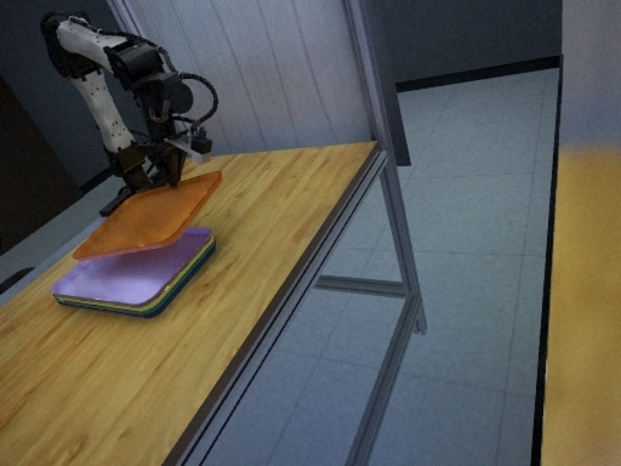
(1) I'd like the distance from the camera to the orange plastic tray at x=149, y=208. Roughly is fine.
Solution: around 0.91 m
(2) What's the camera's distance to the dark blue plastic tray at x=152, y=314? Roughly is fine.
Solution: around 0.74 m
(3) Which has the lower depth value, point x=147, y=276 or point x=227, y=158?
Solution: point x=147, y=276
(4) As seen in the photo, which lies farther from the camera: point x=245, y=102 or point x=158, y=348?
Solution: point x=245, y=102
